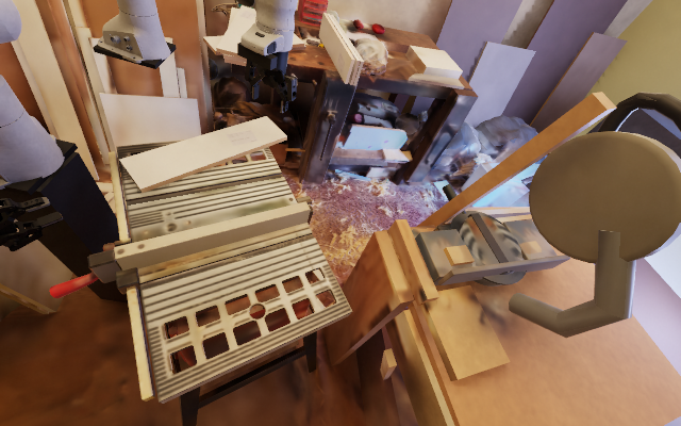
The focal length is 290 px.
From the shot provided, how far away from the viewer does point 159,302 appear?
0.572 meters

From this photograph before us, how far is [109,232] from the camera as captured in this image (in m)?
0.980

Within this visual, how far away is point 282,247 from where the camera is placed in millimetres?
715

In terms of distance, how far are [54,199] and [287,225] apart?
58.6cm

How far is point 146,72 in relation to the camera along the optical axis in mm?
1500

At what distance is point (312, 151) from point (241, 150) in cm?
86.7

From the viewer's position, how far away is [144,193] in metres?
0.705

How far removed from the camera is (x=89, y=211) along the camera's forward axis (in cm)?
86.4

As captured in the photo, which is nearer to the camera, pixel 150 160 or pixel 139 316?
pixel 139 316

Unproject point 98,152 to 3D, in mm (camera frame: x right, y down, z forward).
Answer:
(-1342, -333, 1613)

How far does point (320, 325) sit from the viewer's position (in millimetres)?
627

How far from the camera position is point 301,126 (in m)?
1.984

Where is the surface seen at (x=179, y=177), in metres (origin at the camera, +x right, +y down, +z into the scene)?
(-0.414, -0.092, 0.747)

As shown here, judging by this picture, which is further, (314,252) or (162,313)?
(314,252)

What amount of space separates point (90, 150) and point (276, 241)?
1547 mm

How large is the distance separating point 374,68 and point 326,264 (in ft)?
3.546

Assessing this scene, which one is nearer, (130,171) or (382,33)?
(130,171)

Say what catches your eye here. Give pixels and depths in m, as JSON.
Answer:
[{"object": "table saw", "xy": [225, 276], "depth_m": 0.636}, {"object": "cream board", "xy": [262, 132], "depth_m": 0.920}]
